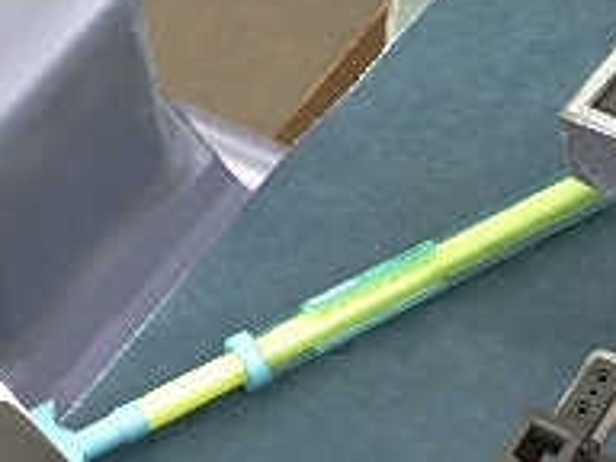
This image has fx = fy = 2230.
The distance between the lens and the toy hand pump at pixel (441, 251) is 1.17 metres.
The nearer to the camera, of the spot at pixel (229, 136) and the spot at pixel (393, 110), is the spot at pixel (393, 110).
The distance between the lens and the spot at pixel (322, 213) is 1.23 metres.
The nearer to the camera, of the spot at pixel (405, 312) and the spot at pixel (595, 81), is the spot at pixel (595, 81).
